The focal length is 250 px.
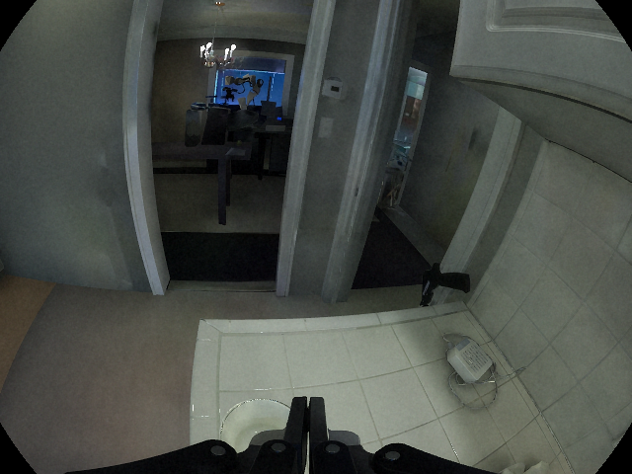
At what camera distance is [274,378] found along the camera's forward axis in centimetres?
35.0

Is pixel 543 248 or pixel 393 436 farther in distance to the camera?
pixel 543 248

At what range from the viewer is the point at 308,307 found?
67.29 inches

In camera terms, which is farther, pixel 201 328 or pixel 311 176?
pixel 311 176

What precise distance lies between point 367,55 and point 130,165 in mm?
1354

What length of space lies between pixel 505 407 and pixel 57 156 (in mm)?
2127

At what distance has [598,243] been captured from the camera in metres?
0.234

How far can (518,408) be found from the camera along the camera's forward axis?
0.299 m

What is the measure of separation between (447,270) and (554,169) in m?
0.398

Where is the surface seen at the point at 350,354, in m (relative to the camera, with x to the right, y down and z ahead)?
(0.061, 0.208, 0.414)

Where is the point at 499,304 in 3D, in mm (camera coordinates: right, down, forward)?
(421, 156, 460)

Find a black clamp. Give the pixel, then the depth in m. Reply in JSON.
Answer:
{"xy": [434, 275], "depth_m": 0.566}

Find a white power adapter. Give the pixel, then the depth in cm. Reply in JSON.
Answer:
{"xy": [474, 368], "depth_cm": 35.9}

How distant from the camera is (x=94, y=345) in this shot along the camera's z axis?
102.5cm

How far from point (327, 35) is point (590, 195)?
1.191 meters

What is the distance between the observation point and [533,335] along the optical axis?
0.355m

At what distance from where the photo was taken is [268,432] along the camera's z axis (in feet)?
0.246

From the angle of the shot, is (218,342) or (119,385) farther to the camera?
(119,385)

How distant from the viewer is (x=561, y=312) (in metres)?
0.300
